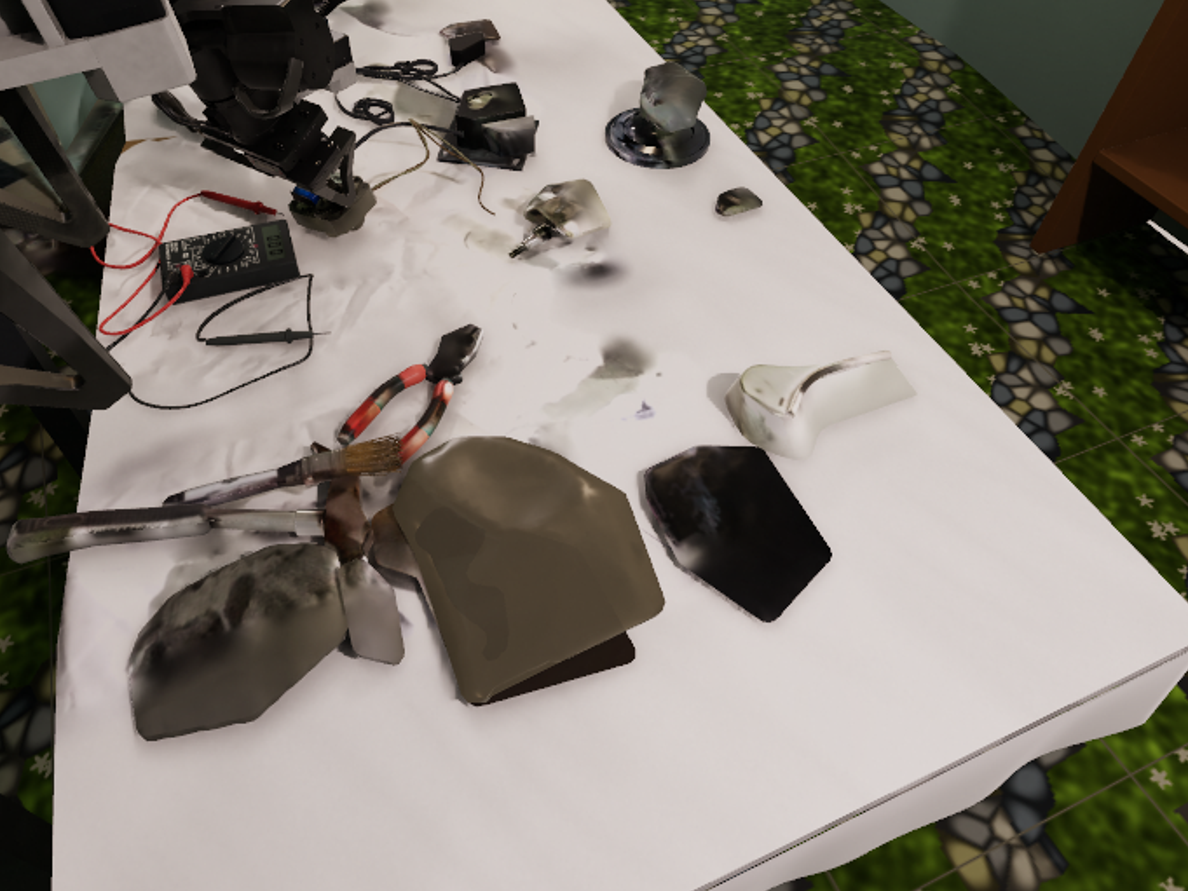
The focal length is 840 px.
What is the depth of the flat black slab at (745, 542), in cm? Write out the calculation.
Physical size ≈ 14.2 cm
Opposite edges: (684, 450), (788, 605)
Apparent size = √((788 − 684)² + (605 − 450)²) = 187 px
Depth = focal length × physical size / apparent size = 840 × 14.2 / 187 = 63.8 cm
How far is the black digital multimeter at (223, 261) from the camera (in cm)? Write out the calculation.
Physical size ≈ 12.1 cm
Opposite edges: (160, 275), (292, 247)
Apparent size = √((292 − 160)² + (275 − 247)²) = 135 px
Depth = focal length × physical size / apparent size = 840 × 12.1 / 135 = 75.3 cm
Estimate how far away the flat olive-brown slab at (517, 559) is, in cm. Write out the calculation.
Physical size ≈ 15.9 cm
Opposite edges: (423, 594), (634, 516)
Apparent size = √((634 − 423)² + (594 − 516)²) = 225 px
Depth = focal length × physical size / apparent size = 840 × 15.9 / 225 = 59.4 cm
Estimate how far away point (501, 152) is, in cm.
94.7
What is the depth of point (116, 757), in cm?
52.3
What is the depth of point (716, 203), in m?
0.909
